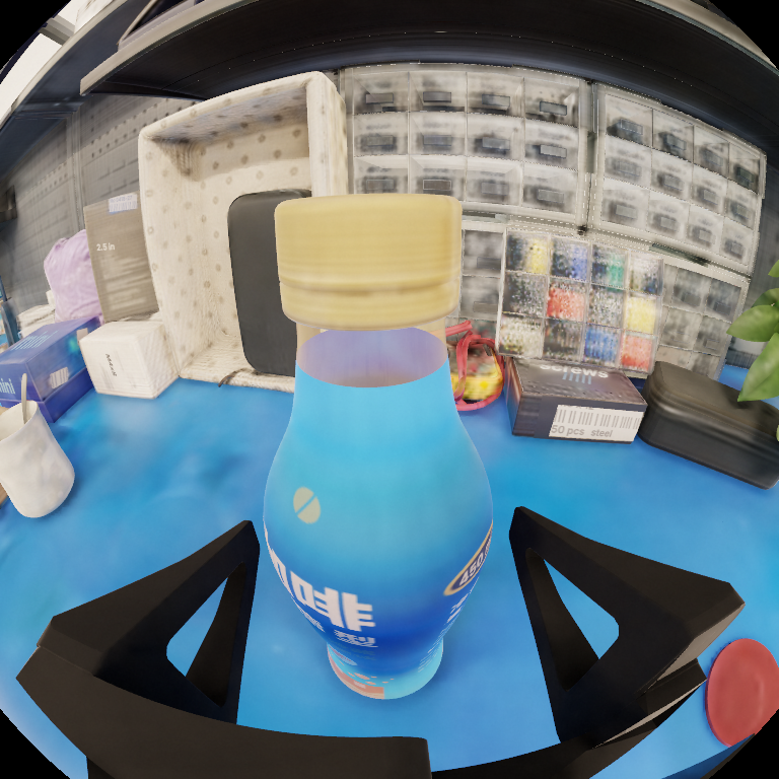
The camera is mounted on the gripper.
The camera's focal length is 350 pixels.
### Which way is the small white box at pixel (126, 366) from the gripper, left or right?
left

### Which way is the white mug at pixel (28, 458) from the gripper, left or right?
left

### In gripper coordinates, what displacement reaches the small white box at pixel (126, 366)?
left: 12.9 inches; down: 0.7 inches; forward: 11.1 inches

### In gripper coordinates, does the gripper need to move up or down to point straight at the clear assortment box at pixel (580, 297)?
up

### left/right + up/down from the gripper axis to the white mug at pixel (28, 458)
left: 12.4 inches; down: 1.6 inches

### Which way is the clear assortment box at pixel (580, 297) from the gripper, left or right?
right

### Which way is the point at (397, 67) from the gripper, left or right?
right

